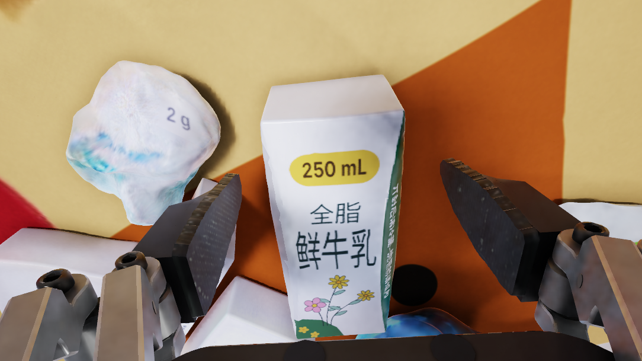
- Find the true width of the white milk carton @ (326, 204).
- 2.1 in
